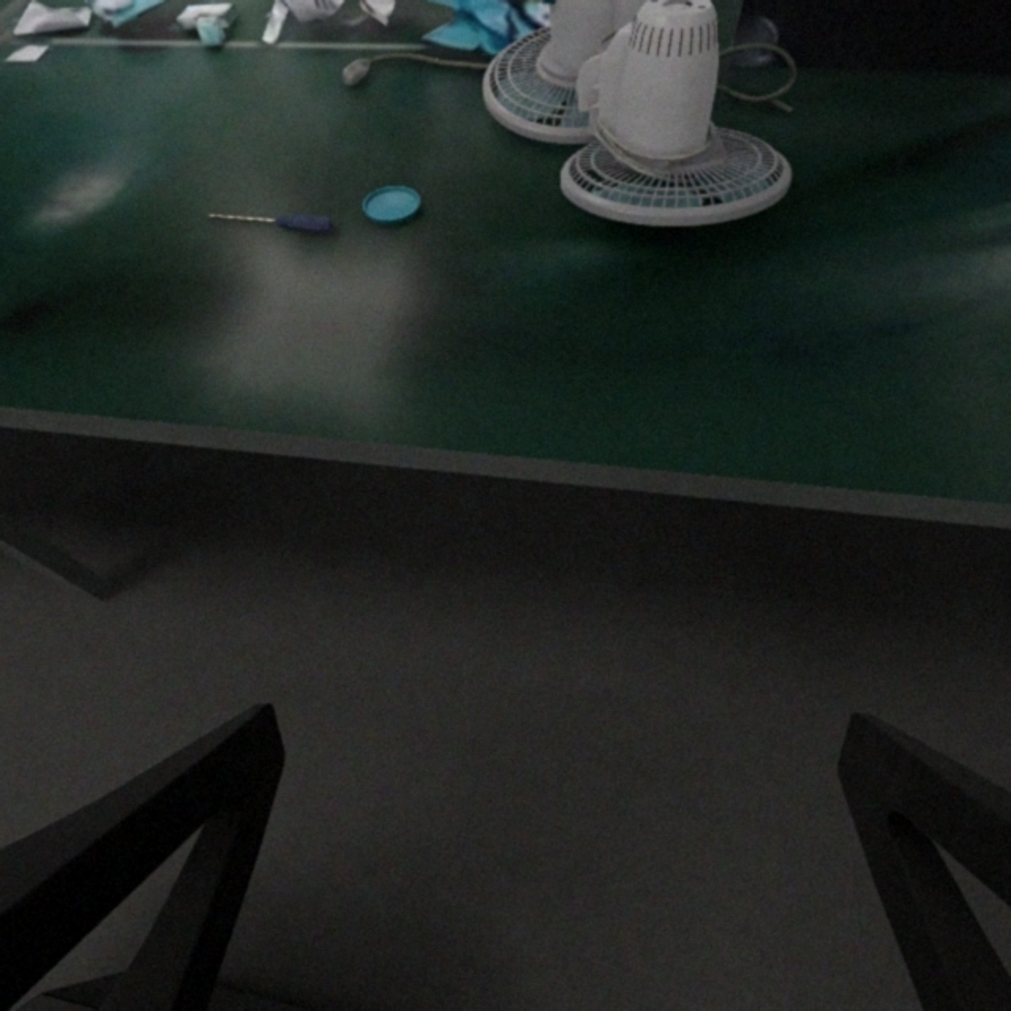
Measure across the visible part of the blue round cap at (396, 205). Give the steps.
Physical size ≈ 5.9 cm
Edge pixels: (363, 205), (419, 205)
Size in the image = 419 − 363 = 56 px
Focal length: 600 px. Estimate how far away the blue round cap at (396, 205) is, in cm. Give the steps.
Distance = focal length × physical size ÷ size in the image = 600 × 5.9 ÷ 56 = 63.2 cm
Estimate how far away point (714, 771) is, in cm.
102.0
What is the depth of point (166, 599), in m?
1.22
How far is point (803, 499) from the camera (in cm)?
44.8
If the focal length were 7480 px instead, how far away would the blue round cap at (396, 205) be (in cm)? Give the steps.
Distance = focal length × physical size ÷ size in the image = 7480 × 5.9 ÷ 56 = 788.1 cm
